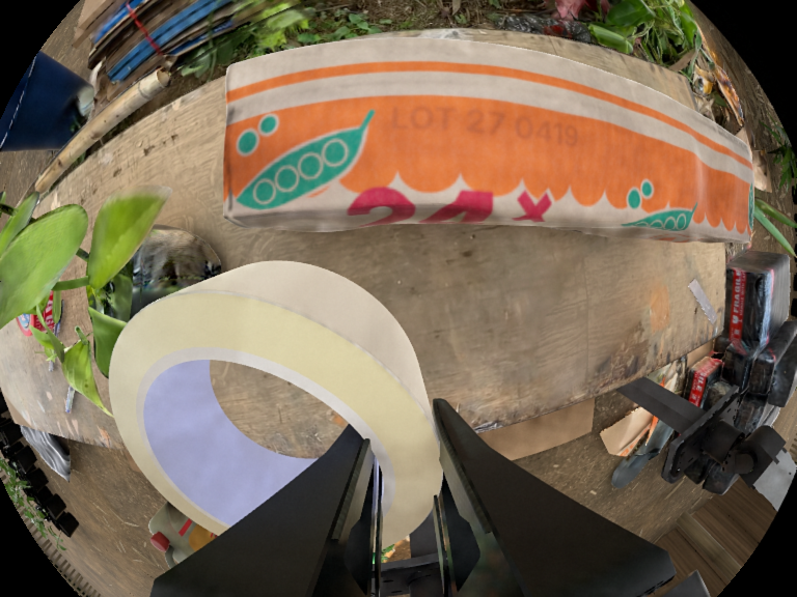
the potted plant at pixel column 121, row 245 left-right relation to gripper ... left
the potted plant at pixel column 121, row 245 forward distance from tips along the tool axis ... 4.2 cm
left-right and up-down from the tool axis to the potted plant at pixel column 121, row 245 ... 14.3 cm left / 5.6 cm up
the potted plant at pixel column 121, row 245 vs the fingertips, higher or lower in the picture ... higher
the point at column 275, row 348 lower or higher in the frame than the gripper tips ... higher
